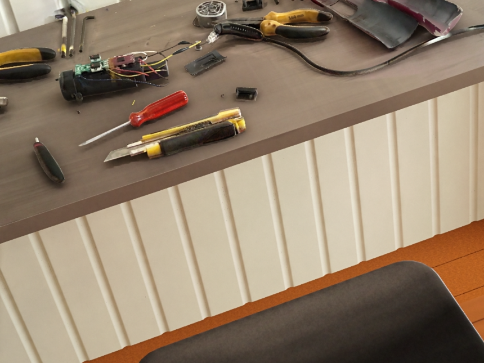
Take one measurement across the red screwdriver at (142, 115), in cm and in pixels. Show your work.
Physical size: about 15.1 cm
Endpoints: (78, 145), (186, 96)
Size in the image = sqrt((186 - 78)^2 + (145 - 96)^2) = 119 px
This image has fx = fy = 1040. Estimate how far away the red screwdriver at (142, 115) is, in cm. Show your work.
Depth = focal length * physical size / size in the image = 1040 * 15.1 / 119 = 132.0 cm
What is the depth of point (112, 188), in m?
1.242
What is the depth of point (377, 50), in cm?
137.9
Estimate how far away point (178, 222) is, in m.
1.870
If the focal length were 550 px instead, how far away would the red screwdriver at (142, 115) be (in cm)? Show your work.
Depth = focal length * physical size / size in the image = 550 * 15.1 / 119 = 69.8 cm
